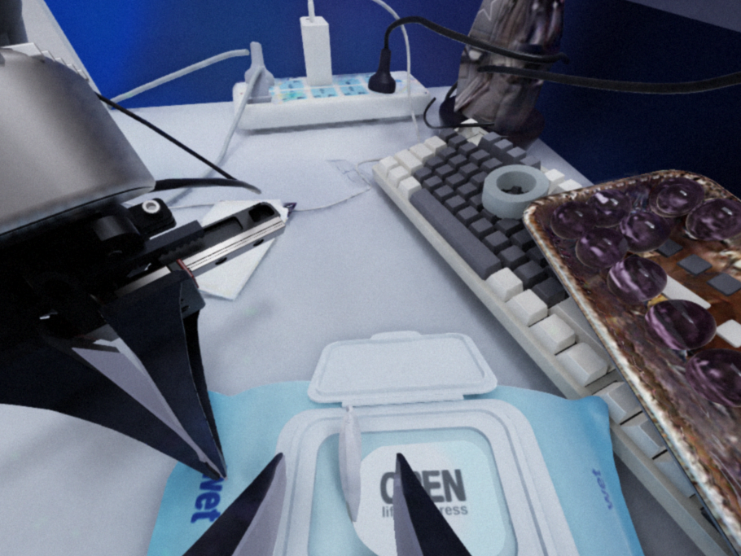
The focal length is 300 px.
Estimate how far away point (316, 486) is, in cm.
12.4
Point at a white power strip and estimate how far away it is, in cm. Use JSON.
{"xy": [359, 106], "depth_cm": 41.6}
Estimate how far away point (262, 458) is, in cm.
13.6
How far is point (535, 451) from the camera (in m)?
0.125
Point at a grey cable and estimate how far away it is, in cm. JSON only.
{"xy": [245, 98], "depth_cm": 35.9}
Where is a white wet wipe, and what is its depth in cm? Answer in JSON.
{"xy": [346, 466], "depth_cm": 10.6}
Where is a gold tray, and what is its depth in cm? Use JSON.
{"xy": [698, 425], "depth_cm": 13.1}
